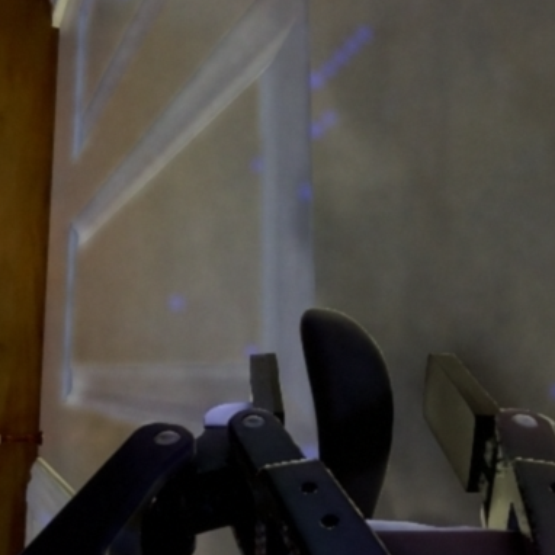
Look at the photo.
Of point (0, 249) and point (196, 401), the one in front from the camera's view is point (196, 401).
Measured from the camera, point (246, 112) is 32.1 cm away.
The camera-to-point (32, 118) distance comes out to 100.7 cm.
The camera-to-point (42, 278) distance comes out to 97.4 cm.
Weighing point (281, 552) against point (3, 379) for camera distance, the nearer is point (281, 552).
